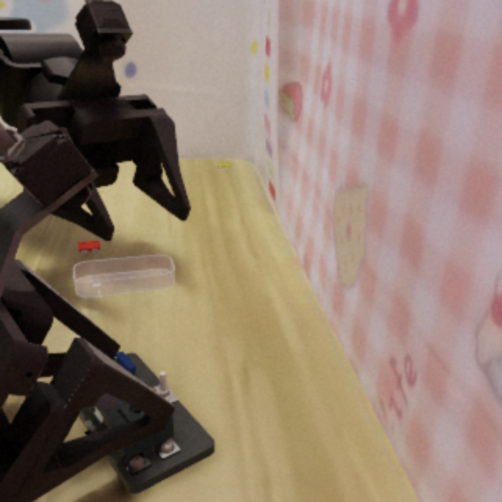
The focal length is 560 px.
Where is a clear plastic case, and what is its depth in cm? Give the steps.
Pixel: (125, 280)
Opposite edges: (73, 280), (175, 271)
Size in pixels = √((175 − 73)² + (280 − 271)²) = 102 px
True size ≈ 8.2 cm
Distance from the camera = focal length × true size / size in pixels = 560 × 8.2 / 102 = 45.0 cm
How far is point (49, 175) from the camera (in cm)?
22.0
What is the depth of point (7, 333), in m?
0.205
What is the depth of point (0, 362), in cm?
20.2
